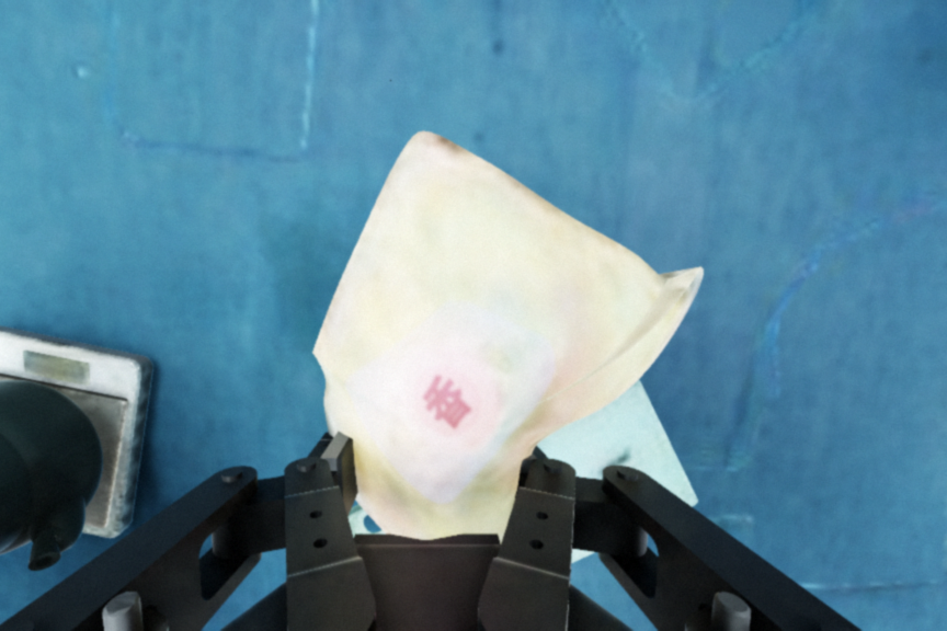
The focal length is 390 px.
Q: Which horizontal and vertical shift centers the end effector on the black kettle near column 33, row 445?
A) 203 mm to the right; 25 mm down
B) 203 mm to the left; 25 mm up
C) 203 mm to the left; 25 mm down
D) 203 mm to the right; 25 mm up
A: C
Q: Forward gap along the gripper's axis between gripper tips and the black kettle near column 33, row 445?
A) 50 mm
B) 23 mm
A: A
